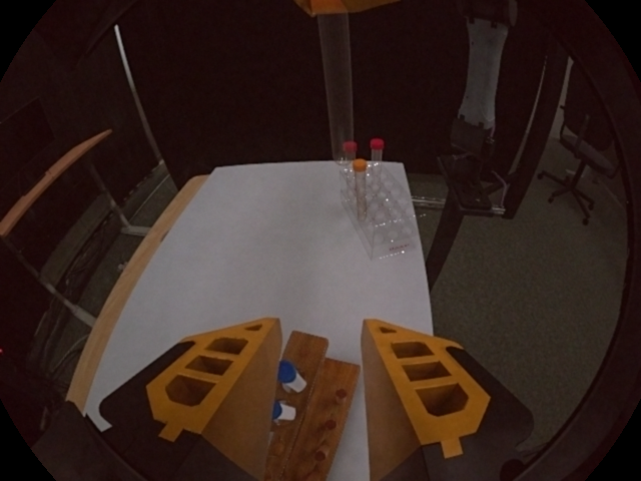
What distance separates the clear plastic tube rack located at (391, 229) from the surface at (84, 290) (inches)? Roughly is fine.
76
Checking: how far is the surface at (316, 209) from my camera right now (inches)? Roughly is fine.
18
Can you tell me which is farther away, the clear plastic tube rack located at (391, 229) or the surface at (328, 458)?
clear plastic tube rack located at (391, 229)
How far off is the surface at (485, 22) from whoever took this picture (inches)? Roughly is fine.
8
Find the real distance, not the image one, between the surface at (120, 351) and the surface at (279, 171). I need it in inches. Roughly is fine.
20
